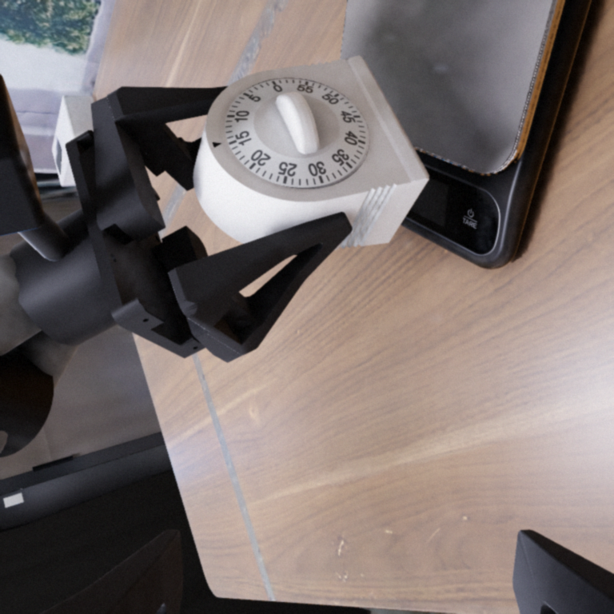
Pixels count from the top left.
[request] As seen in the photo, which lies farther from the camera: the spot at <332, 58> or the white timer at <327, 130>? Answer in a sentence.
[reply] The spot at <332, 58> is more distant.
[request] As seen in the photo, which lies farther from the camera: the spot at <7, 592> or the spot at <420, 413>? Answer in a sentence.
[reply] The spot at <7, 592> is more distant.
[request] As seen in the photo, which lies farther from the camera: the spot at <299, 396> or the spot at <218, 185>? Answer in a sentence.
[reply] The spot at <299, 396> is more distant.
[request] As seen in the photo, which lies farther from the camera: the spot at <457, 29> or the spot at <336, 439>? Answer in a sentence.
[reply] The spot at <336, 439> is more distant.
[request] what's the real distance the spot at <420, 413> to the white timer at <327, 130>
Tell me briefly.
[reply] approx 0.230 m
